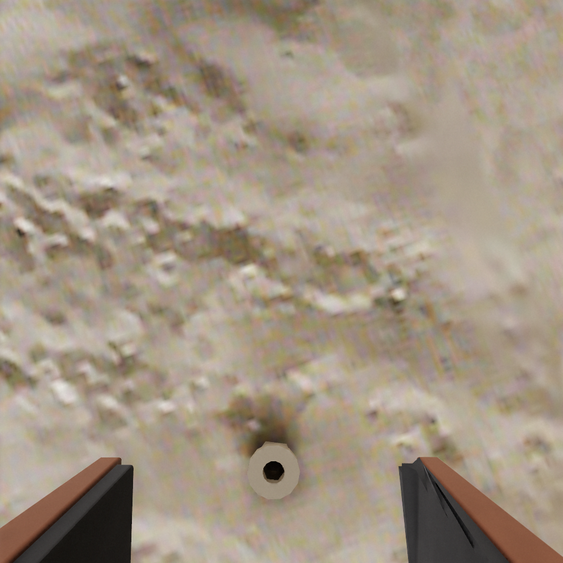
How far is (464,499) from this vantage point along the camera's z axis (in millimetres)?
56

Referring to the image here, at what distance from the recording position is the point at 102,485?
0.062 meters

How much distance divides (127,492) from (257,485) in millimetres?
41

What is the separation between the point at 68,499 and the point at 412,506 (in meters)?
0.059

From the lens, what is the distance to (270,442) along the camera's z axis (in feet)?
0.345

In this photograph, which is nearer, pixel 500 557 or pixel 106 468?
pixel 500 557

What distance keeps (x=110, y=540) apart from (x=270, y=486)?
0.047 metres

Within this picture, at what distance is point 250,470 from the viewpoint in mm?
98

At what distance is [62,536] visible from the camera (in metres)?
0.048

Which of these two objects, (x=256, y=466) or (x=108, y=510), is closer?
(x=108, y=510)

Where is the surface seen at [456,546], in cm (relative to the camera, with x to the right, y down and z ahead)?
(2.4, 3.7, 5.0)

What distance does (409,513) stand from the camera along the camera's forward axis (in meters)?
0.068

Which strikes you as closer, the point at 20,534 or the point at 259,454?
the point at 20,534

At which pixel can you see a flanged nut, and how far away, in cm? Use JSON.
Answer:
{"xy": [282, 478], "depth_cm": 9.8}

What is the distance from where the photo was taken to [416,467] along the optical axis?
2.68 inches

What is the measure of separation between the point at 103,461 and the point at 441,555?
0.200 ft

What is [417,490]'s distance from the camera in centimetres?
6.6

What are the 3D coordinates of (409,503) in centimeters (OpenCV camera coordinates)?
(2.4, 4.2, 6.8)
